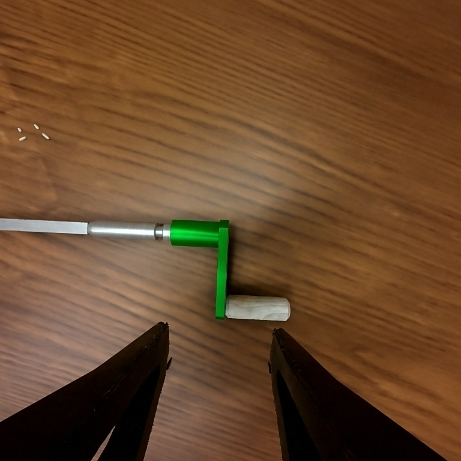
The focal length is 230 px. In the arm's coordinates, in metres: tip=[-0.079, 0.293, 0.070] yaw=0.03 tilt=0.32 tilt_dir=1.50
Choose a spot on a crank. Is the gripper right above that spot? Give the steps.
Crank: at (187, 232)
Where the gripper would land: (222, 299)
Offset right in the image ~ -0.024 m
Offset up in the image ~ 0.043 m
Image right, in the arm's axes = (cos(yaw), sin(yaw)) = (cos(0.03), sin(0.03)) = (1.000, 0.030)
Image up, in the arm's axes = (-sin(yaw), cos(yaw)) = (-0.030, 1.000)
Move = offset right * image right + offset up * image up = -0.024 * (1.000, 0.030) + 0.043 * (-0.030, 1.000) = (-0.025, 0.042) m
Goal = tip + move = (-0.079, 0.293) + (-0.025, 0.042) = (-0.104, 0.335) m
Distance to move = sqrt((-0.025)**2 + 0.042**2) = 0.049 m
Lined up (within 0.02 m)? 0.049 >= 0.02, so no
